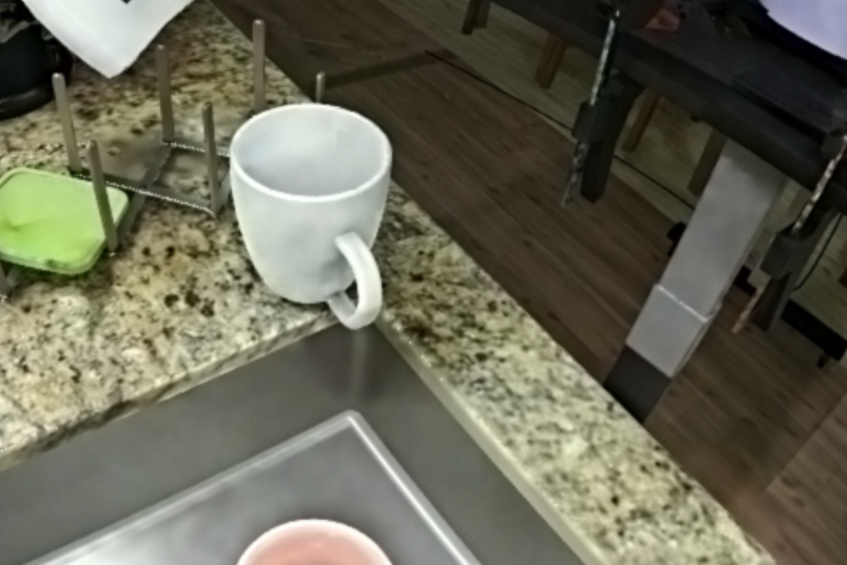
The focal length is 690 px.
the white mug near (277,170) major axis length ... 124 millimetres
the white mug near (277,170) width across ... 86 millimetres
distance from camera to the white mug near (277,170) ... 442 millimetres
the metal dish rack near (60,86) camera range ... 442 millimetres
